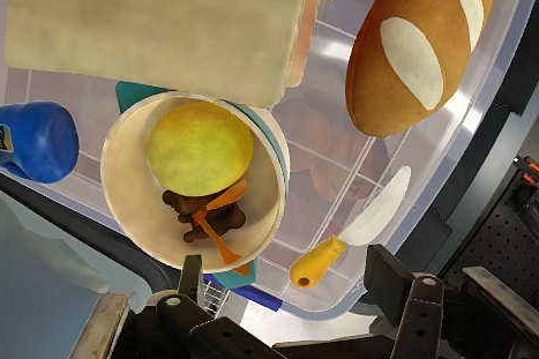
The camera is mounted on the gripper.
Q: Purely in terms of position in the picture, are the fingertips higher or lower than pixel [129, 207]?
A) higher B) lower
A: B
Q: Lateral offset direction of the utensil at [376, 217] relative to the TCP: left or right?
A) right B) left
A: A
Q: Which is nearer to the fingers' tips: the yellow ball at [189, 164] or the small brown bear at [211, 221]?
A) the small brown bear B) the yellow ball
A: B
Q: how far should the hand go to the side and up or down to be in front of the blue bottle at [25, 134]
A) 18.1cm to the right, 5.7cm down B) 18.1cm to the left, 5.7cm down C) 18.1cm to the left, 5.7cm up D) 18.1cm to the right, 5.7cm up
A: C
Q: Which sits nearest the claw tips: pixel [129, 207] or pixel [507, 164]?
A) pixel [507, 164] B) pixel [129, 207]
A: B
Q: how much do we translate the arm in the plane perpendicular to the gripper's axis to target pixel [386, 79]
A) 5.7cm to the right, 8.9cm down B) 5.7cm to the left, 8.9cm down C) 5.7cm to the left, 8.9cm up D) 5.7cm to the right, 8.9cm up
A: D
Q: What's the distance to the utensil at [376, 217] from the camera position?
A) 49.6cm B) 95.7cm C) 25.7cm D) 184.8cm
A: C
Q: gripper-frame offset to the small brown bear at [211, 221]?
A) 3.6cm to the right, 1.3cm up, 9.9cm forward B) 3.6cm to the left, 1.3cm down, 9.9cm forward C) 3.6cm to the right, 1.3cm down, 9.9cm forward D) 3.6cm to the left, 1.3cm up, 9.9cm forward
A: B
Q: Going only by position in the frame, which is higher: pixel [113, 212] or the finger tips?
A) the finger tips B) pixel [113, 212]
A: B
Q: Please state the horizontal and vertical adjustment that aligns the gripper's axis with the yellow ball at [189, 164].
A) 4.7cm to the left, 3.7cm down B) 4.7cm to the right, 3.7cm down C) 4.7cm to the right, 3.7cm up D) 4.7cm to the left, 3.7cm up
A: D
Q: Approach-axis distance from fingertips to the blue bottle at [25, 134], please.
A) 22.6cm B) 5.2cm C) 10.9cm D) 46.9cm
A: C
